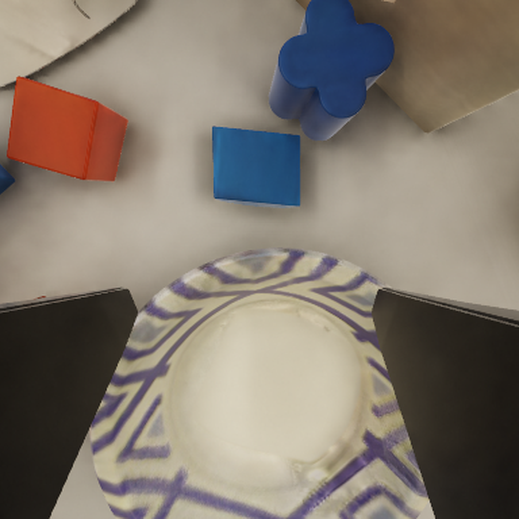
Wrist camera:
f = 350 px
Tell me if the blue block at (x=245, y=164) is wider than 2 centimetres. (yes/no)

yes

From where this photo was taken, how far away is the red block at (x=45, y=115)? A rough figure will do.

The camera is 13 centimetres from the red block at (x=45, y=115).

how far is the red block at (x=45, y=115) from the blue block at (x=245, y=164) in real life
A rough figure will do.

Close to 8 centimetres.

